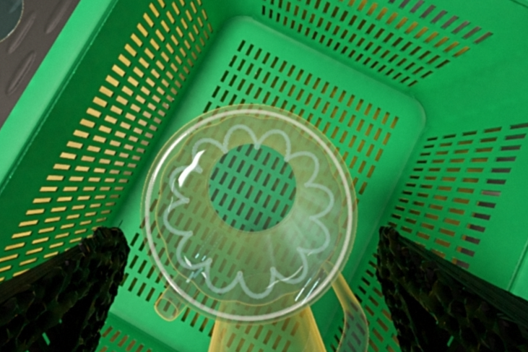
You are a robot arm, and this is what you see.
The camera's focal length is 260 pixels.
alignment move for the green plastic basket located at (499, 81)?
A: left: 0.161 meters; down: 0.039 meters
B: left: 0.161 meters; up: 0.039 meters
C: right: 0.161 meters; up: 0.039 meters
D: right: 0.161 meters; down: 0.039 meters
=> C
Along the gripper's forward direction, how far do the fingertips have left to the green plastic basket?
A: 0.100 meters
B: 0.146 meters
C: 0.068 meters
D: 0.047 meters
=> A
If the gripper were to line up with point (495, 35), would it shift left or right?
A: right
B: left
=> A
